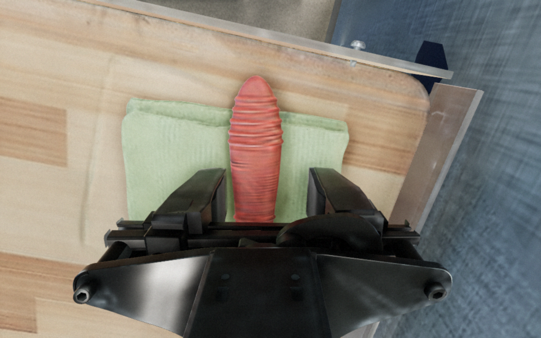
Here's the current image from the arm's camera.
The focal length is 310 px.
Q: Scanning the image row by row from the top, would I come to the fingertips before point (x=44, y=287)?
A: Yes.
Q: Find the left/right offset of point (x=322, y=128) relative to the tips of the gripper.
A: That's 2.7 centimetres to the right.
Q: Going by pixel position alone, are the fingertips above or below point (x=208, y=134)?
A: The fingertips appear below point (x=208, y=134) in the photo.
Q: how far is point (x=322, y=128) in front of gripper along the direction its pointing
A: 1.4 centimetres forward.
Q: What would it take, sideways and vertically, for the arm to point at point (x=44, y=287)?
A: 13.2 centimetres to the left and 7.0 centimetres down.
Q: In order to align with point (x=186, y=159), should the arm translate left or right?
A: I'd say left.
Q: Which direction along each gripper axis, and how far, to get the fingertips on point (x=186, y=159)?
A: Shift 3.8 centimetres to the left, 1.2 centimetres up and 0.8 centimetres forward.
